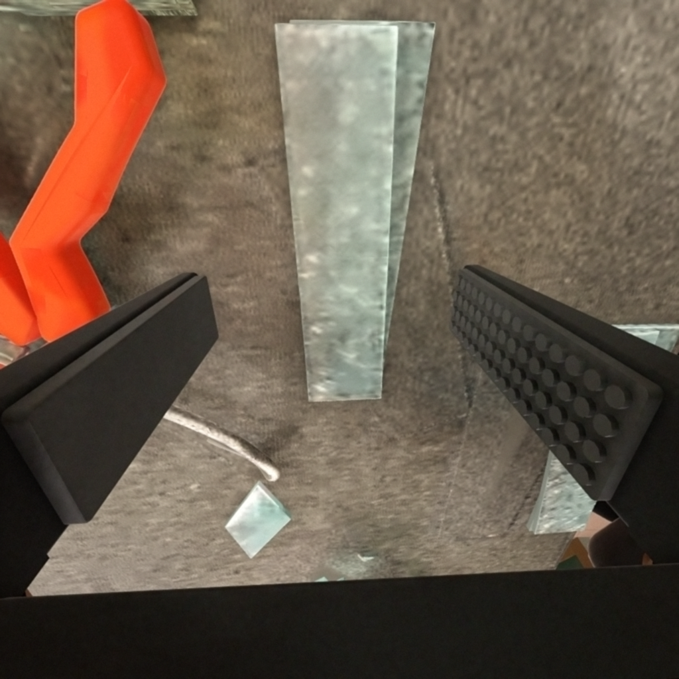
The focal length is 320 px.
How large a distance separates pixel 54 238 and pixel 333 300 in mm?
101

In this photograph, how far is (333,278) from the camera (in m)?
0.143

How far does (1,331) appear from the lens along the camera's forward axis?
0.376 feet

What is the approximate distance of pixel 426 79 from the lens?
0.116 m

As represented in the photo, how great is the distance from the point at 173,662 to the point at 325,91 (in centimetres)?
14.2

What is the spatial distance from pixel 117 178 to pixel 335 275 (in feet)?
0.276

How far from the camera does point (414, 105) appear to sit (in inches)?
4.69

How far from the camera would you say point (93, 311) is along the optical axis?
119mm

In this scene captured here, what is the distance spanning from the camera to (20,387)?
4.1 centimetres

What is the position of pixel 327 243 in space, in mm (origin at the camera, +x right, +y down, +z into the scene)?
(-5, -41, 137)

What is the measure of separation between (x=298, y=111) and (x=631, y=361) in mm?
124

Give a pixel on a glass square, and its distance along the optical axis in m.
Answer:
(253, 513), 0.218 m

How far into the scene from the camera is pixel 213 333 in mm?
97

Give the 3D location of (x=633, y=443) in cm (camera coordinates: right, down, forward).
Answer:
(3.9, 1.4, 4.2)

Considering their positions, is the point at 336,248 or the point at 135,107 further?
the point at 336,248

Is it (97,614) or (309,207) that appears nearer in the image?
(97,614)

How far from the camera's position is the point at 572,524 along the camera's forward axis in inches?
8.75

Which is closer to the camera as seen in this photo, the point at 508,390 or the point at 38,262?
the point at 508,390
